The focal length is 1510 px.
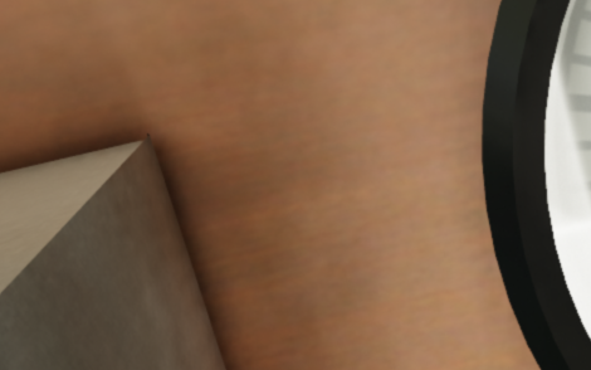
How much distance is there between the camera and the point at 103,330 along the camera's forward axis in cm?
17.4

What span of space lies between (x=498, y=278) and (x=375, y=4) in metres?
0.039

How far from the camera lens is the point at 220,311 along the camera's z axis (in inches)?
8.12

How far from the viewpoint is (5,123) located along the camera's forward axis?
0.665 feet

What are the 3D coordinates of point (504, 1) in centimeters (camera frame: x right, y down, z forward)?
(1.9, -1.6, 13.4)

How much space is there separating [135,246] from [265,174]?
0.070 feet

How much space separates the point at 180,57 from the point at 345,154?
2.4cm

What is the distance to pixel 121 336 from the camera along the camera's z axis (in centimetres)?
17.8

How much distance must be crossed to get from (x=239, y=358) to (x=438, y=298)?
0.097 ft

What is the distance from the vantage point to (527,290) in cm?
13.9

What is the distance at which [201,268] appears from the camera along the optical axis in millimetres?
205

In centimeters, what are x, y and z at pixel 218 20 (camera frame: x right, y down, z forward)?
(-1.0, -2.0, 19.2)

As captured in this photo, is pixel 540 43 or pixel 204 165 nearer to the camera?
pixel 540 43

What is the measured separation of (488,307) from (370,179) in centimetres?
2.3

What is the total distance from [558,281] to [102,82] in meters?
0.080

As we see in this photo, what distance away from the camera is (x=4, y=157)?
20.5 cm

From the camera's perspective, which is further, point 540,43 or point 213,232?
point 213,232

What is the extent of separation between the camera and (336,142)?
19.4 cm

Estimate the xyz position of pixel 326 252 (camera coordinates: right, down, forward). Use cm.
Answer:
(0.4, 0.9, 20.0)

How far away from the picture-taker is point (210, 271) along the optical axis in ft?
0.671

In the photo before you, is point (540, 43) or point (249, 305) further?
point (249, 305)
